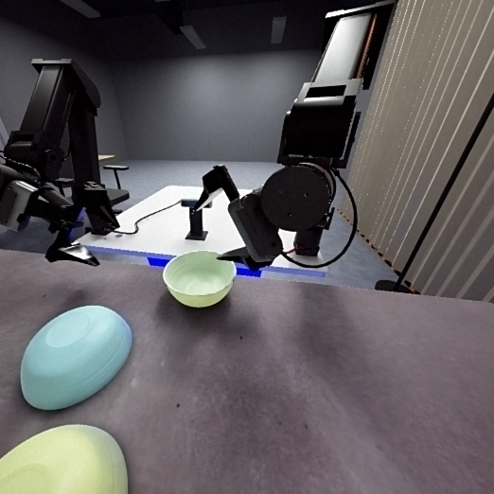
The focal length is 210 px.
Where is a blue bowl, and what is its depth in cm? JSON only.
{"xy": [59, 357], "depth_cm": 24.5}
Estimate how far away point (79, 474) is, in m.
0.16
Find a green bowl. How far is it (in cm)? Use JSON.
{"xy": [199, 270], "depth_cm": 44.8}
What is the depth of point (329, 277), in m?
1.60
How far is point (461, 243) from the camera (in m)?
1.14
